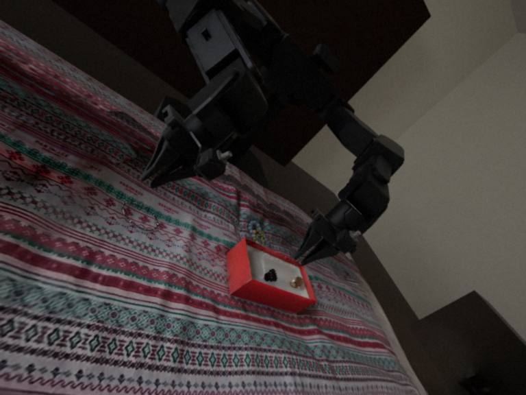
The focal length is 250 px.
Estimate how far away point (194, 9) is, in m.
0.40
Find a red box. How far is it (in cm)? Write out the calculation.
Position in the image: (281, 295)
Endpoints: (264, 304), (279, 253)
Apparent size = sqrt((279 - 264)^2 + (304 - 253)^2) = 53 px
Real size ≈ 10.9 cm
Depth = focal length * real size / apparent size = 250 * 10.9 / 53 = 51.4 cm
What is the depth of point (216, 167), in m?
0.28
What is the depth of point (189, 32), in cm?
41.7
